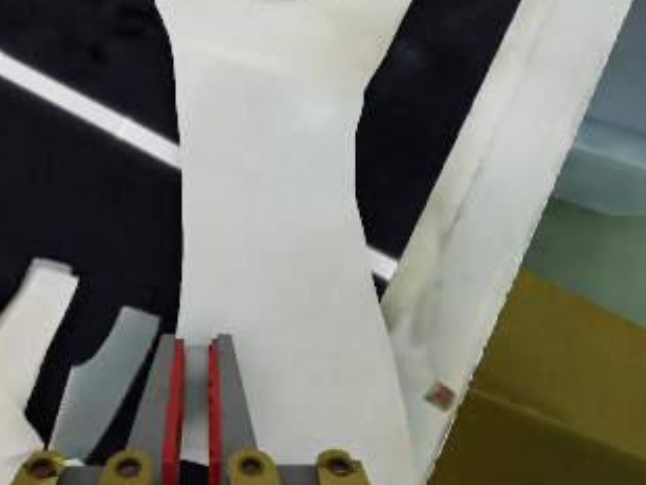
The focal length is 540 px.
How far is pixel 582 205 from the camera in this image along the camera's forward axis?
1156mm

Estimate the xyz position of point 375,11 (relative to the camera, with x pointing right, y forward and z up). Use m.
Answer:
(0.021, 0.247, 0.106)

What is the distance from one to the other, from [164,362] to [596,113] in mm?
774

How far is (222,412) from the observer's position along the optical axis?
146 millimetres

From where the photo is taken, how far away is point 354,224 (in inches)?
9.15

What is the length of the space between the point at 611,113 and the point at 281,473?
78.4cm

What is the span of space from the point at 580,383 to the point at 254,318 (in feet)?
2.34

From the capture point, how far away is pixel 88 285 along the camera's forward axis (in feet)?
0.70

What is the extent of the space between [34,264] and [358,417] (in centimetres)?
14.2

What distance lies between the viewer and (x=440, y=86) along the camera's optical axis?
0.25m

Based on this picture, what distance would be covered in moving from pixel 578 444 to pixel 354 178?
1.303 feet

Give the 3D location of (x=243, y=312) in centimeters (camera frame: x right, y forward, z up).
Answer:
(-3.2, 20.4, -2.6)

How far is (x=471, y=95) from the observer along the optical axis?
10.07 inches

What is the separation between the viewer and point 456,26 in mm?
257

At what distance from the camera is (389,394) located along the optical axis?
219 mm

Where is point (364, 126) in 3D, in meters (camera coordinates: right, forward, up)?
(0.016, 0.245, 0.052)

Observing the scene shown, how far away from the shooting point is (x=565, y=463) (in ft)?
1.73
